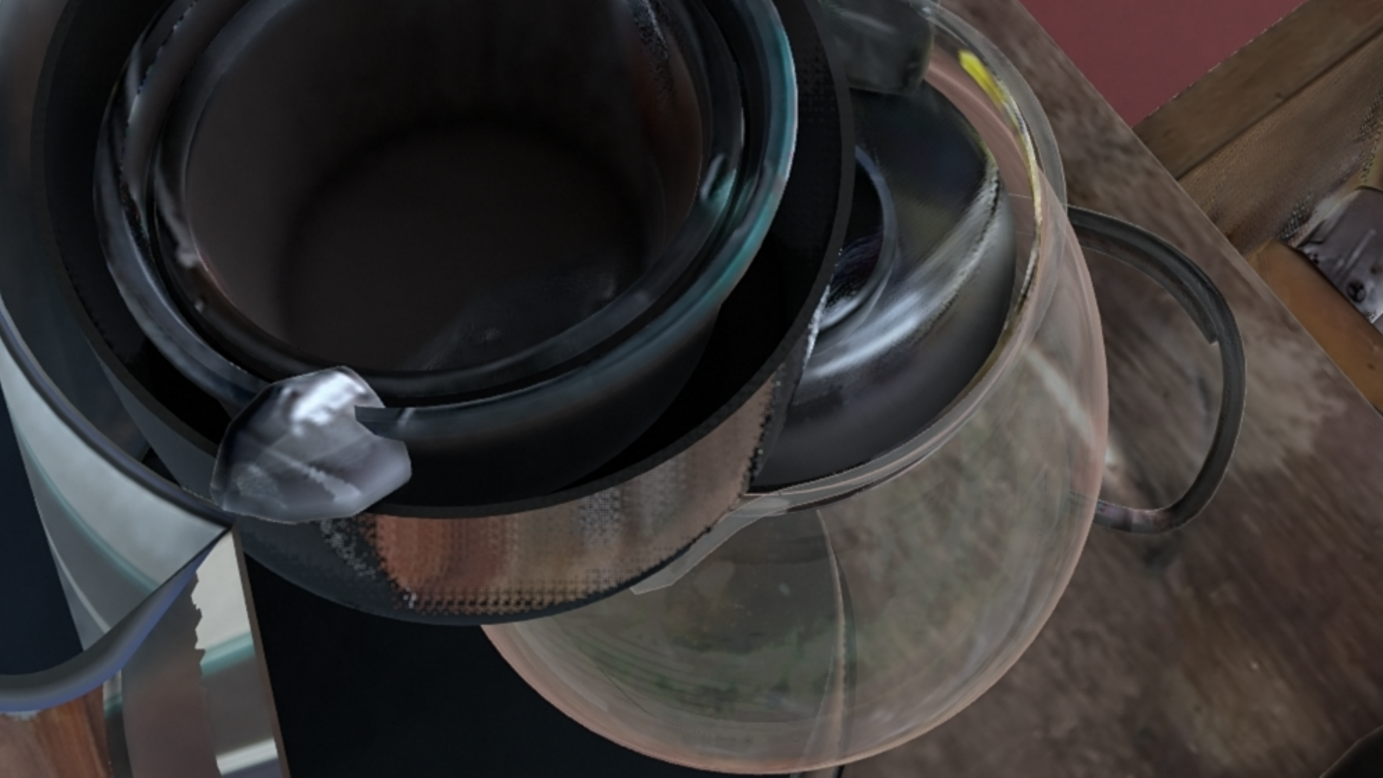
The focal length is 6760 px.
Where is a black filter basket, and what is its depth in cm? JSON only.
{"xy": [438, 228], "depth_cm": 112.9}
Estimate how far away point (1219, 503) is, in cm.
132.3
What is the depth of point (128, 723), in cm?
108.3
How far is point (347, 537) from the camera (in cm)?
106.3
